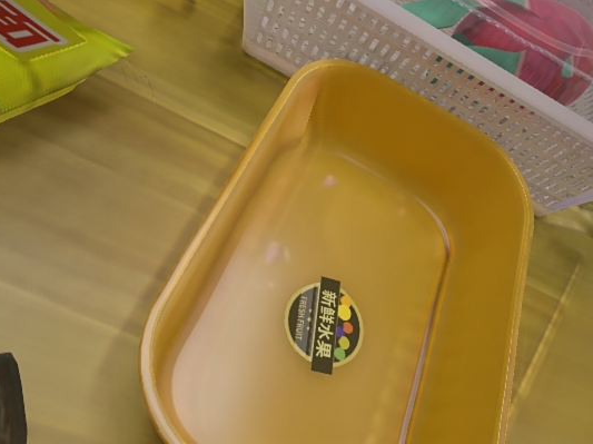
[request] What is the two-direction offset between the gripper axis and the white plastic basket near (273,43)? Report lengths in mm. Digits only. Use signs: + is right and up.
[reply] [-35, 76]
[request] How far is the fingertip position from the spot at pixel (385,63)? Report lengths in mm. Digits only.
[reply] 281
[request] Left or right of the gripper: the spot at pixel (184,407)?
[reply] left
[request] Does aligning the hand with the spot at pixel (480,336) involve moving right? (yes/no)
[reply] yes
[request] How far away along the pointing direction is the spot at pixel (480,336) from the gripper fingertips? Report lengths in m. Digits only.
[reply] 0.195
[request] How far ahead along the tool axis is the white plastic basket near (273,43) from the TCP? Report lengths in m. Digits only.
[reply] 0.299
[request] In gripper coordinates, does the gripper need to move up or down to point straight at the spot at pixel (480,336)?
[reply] down
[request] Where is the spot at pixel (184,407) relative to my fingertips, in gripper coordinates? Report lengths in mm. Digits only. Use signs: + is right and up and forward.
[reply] [-65, -97, 158]
